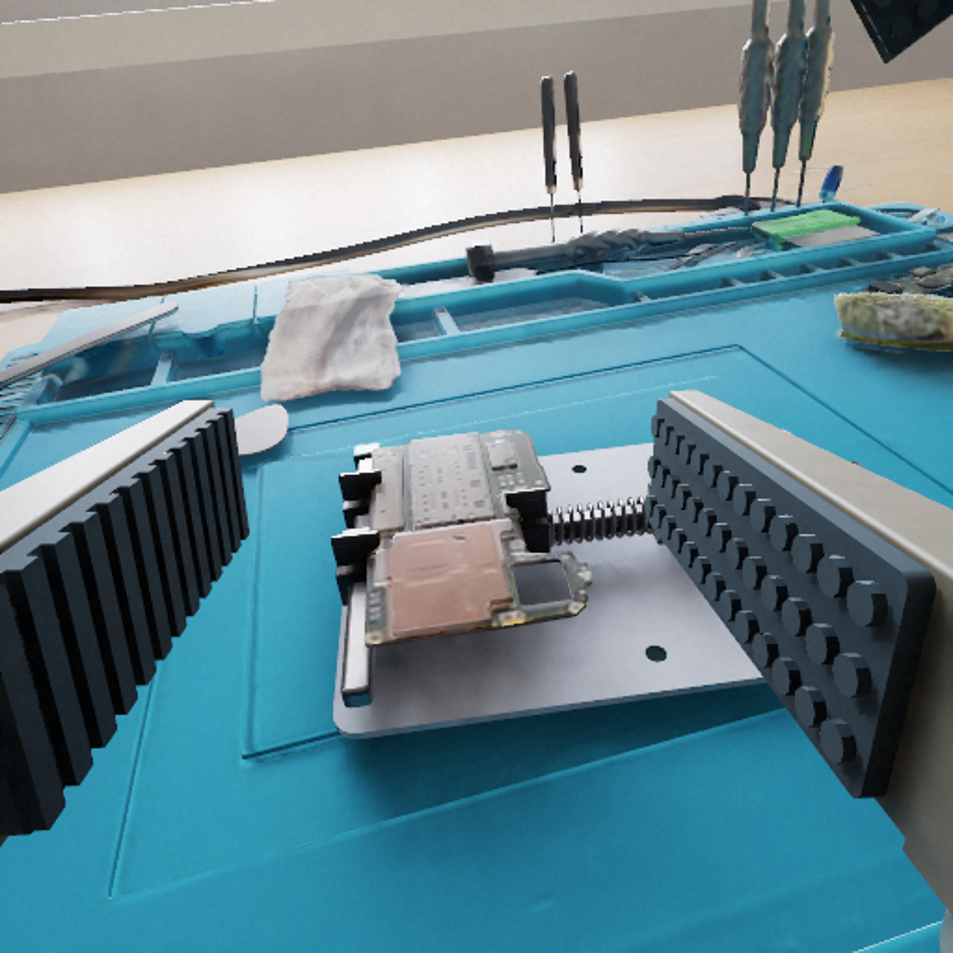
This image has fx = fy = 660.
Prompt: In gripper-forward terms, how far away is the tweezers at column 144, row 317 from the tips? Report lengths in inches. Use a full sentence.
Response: Ignoring sideways offset, the tweezers at column 144, row 317 are ahead of the fingertips along the approach axis by 7.0 inches.

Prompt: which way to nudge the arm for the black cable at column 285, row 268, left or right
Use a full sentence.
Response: The lateral correction needed for the black cable at column 285, row 268 is to the left.

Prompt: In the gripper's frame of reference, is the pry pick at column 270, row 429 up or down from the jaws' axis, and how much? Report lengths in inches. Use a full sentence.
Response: The gripper's vertical error to the pry pick at column 270, row 429, expressed in its own frame, is 1.0 inches down.

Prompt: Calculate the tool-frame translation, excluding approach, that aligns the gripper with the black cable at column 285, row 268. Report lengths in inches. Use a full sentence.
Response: The alignment correction needed for the black cable at column 285, row 268 in gripper coordinates is 3.2 inches left and 0.7 inches up.

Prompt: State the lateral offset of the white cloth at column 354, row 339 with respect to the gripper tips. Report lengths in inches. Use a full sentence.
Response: The side-to-side move that centers the gripper on the white cloth at column 354, row 339 is 1.4 inches left.

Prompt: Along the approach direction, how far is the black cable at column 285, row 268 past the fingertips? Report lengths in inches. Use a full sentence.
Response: To be level with the black cable at column 285, row 268, the gripper must still advance 10.3 inches.

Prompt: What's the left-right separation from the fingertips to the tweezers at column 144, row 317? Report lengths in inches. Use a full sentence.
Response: The TCP must translate sideways to align with the tweezers at column 144, row 317, by 4.7 inches left.

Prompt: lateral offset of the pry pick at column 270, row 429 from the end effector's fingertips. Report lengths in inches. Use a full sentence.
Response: In the left-right direction, the pry pick at column 270, row 429 is displaced from the claw by 2.2 inches left.

